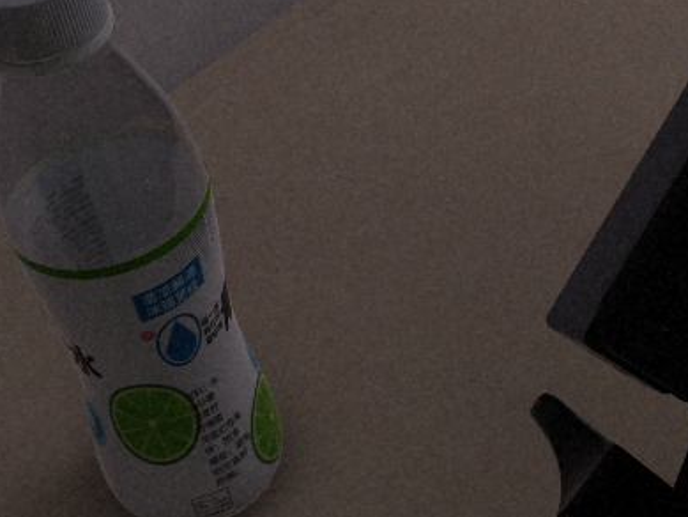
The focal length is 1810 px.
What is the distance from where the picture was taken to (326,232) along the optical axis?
30.07 inches

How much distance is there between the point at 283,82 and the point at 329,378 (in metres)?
0.193

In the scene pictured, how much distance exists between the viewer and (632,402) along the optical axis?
0.667 metres

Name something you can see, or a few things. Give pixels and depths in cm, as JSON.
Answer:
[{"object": "clear bottle", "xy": [89, 195], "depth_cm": 54.9}]

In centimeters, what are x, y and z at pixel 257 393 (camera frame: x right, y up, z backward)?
(-3.1, -4.8, -64.3)

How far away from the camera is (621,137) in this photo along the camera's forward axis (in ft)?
2.544

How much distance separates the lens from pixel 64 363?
734 millimetres

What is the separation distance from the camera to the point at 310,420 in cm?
68.8

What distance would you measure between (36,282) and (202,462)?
0.095 m

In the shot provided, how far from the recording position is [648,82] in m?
0.799

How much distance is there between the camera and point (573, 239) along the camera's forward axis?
0.735m

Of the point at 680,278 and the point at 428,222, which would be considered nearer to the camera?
the point at 680,278

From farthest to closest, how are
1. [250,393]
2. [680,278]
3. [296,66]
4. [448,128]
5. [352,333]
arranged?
[296,66], [448,128], [352,333], [250,393], [680,278]

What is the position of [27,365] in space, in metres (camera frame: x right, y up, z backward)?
(-0.129, -0.044, -0.737)

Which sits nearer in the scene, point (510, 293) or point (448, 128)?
point (510, 293)

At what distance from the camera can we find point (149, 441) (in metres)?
0.625

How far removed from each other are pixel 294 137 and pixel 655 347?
0.484 m

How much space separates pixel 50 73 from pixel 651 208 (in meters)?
0.234
